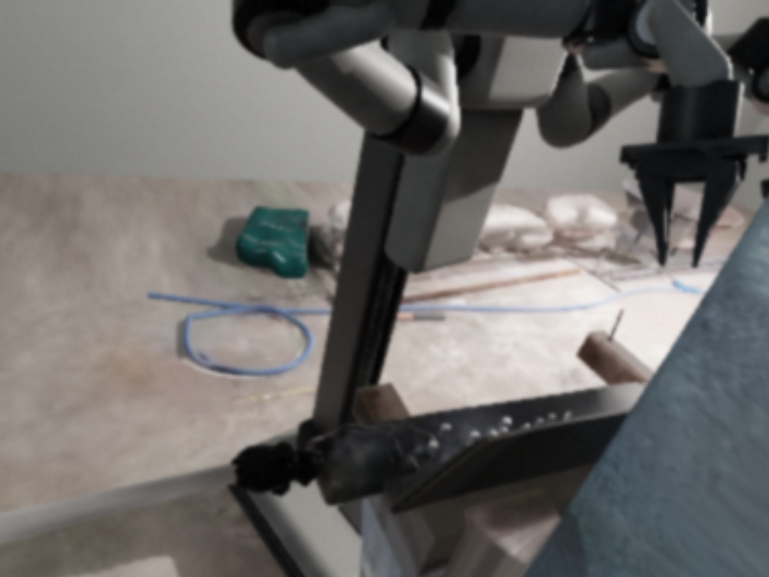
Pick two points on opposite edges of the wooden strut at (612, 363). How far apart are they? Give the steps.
Actual size ≈ 5.3 cm
Opposite edges: (601, 378), (626, 347)
Apparent size = sqrt((626 - 601)^2 + (378 - 347)^2) = 40 px
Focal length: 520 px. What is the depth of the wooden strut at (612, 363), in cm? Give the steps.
Distance from the camera = focal length * actual size / apparent size = 520 * 5.3 / 40 = 68.9 cm
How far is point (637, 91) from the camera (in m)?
0.913
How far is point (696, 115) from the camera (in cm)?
41.1
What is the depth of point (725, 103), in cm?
40.5
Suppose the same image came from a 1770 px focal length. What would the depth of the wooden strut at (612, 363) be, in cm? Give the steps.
Distance from the camera = focal length * actual size / apparent size = 1770 * 5.3 / 40 = 234.5 cm
